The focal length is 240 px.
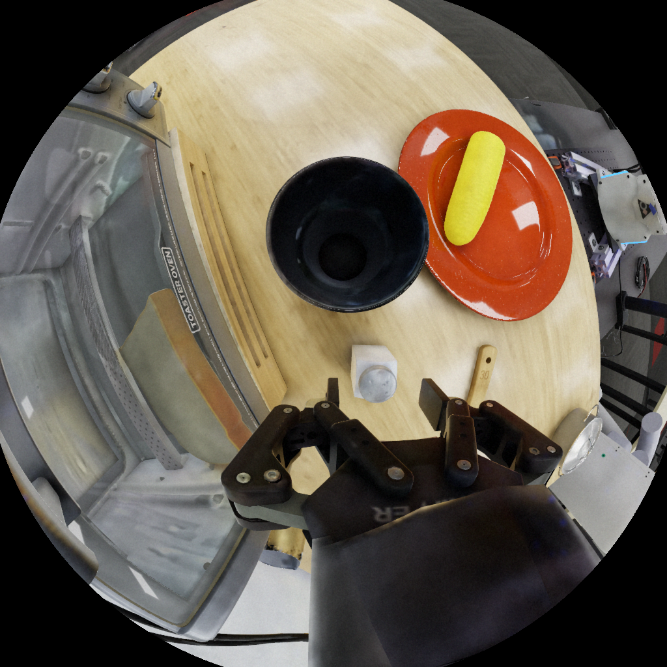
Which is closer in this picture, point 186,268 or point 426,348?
point 186,268

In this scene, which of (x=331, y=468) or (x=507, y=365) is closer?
(x=331, y=468)

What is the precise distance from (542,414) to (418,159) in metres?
0.402

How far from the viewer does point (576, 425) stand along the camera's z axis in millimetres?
236

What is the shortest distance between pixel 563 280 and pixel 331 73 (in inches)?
15.49

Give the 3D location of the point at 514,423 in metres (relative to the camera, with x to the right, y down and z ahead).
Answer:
(0.090, 0.044, 0.091)

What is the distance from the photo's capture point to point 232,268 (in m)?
0.219

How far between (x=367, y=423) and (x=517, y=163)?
1.255 feet

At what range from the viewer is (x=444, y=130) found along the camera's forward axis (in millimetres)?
178

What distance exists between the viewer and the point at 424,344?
248mm

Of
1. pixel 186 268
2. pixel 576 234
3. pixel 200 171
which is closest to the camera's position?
pixel 186 268

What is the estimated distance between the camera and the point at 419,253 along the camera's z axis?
109mm

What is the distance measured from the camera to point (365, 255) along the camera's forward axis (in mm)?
224

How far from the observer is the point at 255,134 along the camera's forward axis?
0.653 ft

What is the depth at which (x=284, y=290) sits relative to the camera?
0.780 ft

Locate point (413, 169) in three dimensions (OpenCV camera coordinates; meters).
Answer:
(0.079, -0.160, 0.190)

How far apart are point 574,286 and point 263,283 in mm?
432
